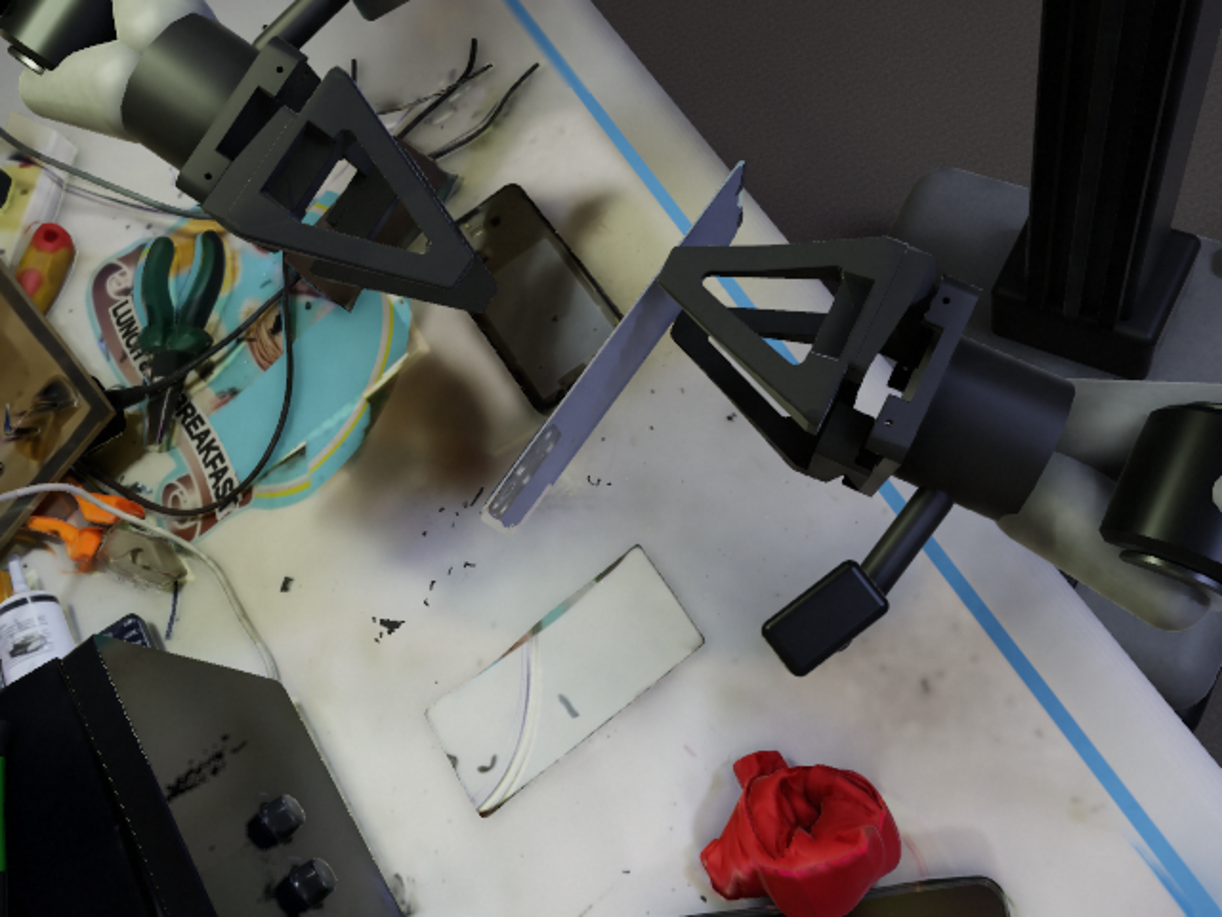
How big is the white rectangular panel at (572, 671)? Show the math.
True size: about 15.5 cm
Opposite edges: (452, 766), (673, 592)
Apparent size = sqrt((673 - 452)^2 + (766 - 592)^2) = 281 px
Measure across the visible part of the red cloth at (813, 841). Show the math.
True size: about 8.1 cm
Opposite edges: (729, 817), (897, 865)
Apparent size = sqrt((897 - 729)^2 + (865 - 817)^2) = 175 px
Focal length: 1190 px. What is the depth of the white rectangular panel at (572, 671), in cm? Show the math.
Distance = focal length * true size / apparent size = 1190 * 15.5 / 281 = 65.6 cm
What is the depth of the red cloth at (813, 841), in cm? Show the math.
Distance = focal length * true size / apparent size = 1190 * 8.1 / 175 = 55.1 cm
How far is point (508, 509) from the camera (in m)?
0.44
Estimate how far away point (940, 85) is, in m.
1.61
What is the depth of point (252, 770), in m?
0.59
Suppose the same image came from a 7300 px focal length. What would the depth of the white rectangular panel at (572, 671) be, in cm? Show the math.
Distance = focal length * true size / apparent size = 7300 * 15.5 / 281 = 402.7 cm
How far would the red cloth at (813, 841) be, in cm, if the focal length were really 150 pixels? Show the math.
Distance = focal length * true size / apparent size = 150 * 8.1 / 175 = 6.9 cm
